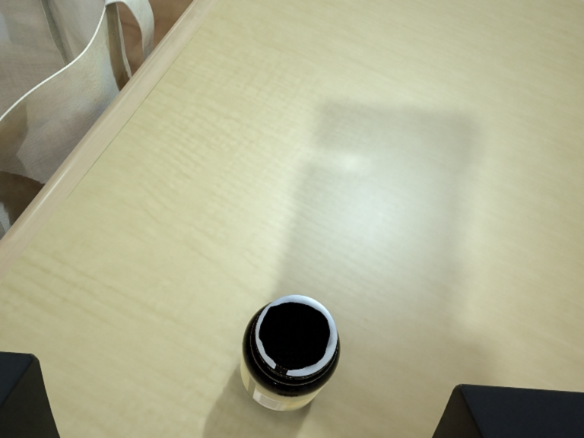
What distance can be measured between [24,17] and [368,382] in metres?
0.446

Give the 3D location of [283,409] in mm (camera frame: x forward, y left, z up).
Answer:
(307, 5, -101)

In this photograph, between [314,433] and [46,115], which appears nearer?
[314,433]

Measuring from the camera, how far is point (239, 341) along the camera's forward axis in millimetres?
338

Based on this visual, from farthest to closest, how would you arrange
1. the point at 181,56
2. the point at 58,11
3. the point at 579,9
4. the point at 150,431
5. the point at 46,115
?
1. the point at 58,11
2. the point at 579,9
3. the point at 181,56
4. the point at 46,115
5. the point at 150,431

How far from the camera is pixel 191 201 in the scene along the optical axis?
14.68 inches

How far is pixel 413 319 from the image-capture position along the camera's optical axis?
35.3 centimetres

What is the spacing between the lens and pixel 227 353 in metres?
0.334

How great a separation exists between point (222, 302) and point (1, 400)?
1.003 feet

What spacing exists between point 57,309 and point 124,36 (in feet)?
3.878

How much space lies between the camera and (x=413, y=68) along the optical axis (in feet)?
1.430

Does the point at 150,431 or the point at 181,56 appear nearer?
the point at 150,431

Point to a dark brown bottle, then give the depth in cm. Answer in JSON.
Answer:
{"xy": [286, 364], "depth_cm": 33.0}

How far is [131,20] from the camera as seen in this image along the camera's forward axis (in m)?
1.403

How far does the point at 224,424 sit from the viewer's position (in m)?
0.318

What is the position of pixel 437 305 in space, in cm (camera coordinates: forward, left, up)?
(35.9, -9.0, -5.3)

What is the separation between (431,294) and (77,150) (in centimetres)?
24.8

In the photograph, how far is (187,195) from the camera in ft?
1.228
